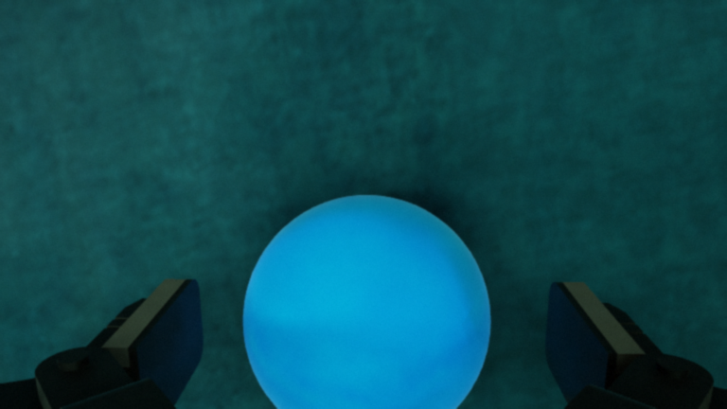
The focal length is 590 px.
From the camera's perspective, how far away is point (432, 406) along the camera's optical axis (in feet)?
0.42

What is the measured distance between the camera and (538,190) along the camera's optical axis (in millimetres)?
173

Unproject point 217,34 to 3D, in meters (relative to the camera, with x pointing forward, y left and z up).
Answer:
(0.164, 0.041, 0.047)

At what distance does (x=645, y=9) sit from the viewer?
16.0 cm

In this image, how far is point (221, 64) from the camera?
6.55 inches

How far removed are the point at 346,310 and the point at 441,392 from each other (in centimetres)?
2.8

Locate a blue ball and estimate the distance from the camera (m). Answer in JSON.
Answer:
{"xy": [348, 307], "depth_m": 0.121}

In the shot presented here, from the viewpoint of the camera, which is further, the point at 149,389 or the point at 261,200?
the point at 261,200

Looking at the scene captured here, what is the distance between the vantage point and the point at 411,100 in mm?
168

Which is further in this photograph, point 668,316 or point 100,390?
point 668,316

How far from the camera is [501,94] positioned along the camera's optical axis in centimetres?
16.7

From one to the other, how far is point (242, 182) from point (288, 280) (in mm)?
55

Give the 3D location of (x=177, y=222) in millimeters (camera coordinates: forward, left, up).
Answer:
(178, 56, -5)

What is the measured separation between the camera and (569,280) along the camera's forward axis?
18.0 cm

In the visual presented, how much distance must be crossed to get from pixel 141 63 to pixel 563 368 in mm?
136

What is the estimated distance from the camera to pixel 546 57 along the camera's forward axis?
16.4cm

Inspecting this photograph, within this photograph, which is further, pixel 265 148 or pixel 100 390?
pixel 265 148

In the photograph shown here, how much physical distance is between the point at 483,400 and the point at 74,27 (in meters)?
0.17
